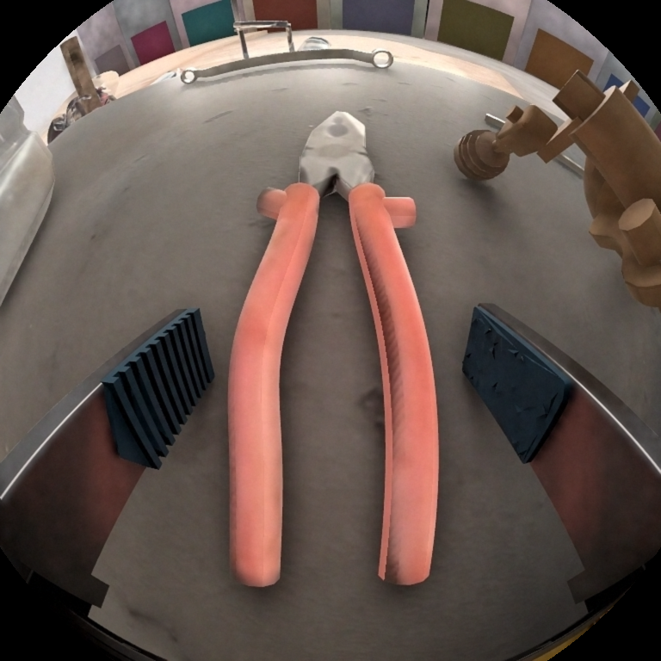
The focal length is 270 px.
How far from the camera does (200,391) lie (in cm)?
7.3

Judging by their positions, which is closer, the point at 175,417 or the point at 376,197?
the point at 175,417

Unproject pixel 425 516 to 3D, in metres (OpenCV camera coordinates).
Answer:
(0.023, 0.046, 0.053)

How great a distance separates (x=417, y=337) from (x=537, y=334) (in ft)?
0.104

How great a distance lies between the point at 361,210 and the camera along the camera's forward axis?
86mm

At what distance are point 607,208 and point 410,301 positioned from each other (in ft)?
0.303

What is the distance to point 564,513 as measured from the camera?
2.9cm

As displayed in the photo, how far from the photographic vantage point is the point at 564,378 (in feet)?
0.120

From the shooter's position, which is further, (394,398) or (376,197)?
(376,197)

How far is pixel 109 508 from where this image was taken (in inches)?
1.25

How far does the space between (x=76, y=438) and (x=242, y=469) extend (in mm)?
40

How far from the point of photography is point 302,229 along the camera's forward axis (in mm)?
84

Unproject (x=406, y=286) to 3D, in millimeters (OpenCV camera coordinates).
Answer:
(22, -13, 75)

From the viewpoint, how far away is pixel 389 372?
69mm

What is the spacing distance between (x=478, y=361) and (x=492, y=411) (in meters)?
0.016

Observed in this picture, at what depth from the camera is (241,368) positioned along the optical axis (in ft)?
0.221

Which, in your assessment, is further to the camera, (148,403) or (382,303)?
(382,303)

